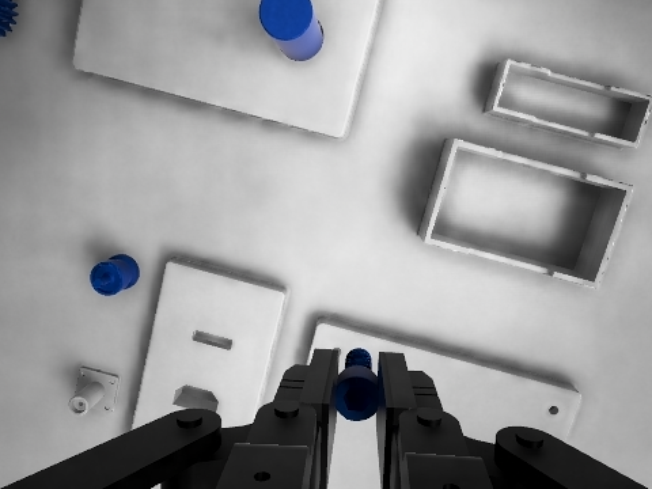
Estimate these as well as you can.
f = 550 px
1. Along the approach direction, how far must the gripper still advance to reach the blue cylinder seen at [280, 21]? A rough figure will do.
about 3 centimetres
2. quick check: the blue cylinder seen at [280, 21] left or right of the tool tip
left
